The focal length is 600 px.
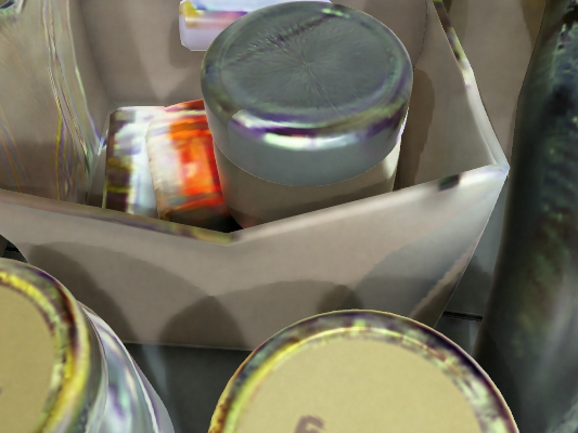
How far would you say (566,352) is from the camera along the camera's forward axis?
0.14 m

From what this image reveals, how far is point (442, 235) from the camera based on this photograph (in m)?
0.16

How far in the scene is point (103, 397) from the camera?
13.2 centimetres

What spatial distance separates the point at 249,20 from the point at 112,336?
9.3 centimetres

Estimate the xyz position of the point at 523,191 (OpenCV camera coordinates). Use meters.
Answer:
(0.061, -0.007, 0.154)

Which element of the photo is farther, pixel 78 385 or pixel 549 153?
pixel 549 153

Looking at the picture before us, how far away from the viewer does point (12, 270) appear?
0.14m

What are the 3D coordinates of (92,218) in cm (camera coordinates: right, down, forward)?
(-4.7, 0.0, 14.4)

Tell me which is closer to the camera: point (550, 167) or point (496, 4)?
point (550, 167)

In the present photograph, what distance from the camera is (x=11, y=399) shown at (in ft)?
0.40

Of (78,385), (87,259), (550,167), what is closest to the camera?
(78,385)

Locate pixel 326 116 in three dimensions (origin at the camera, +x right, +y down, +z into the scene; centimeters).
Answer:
(0.9, -2.5, 14.7)

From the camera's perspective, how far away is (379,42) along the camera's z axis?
6.36 inches

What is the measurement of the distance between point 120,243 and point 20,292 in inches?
1.27

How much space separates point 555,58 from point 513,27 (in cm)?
12.3

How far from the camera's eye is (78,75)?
10.06 inches

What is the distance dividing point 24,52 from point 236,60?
8.6 centimetres

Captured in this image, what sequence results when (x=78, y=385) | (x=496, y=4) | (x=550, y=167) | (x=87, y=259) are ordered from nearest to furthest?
(x=78, y=385) < (x=550, y=167) < (x=87, y=259) < (x=496, y=4)

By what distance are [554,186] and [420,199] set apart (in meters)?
0.04

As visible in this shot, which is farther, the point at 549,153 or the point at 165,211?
the point at 165,211

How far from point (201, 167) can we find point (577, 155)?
0.380ft

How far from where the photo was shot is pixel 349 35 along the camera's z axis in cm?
16.4

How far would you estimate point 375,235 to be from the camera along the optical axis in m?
0.15
